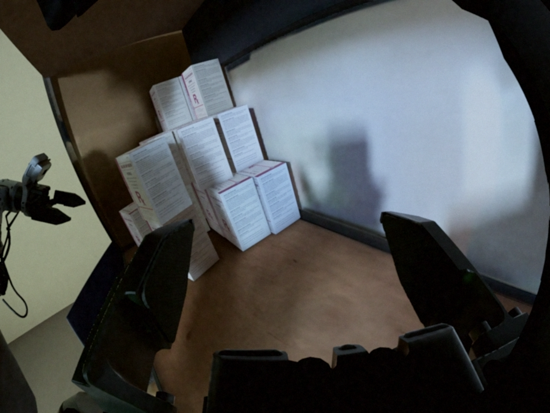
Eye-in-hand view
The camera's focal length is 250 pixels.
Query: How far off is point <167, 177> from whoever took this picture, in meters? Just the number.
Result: 0.340
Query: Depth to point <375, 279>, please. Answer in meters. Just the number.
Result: 0.292
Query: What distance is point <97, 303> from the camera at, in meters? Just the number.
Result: 0.680
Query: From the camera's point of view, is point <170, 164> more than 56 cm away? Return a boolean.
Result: false
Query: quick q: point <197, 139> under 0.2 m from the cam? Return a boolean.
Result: false
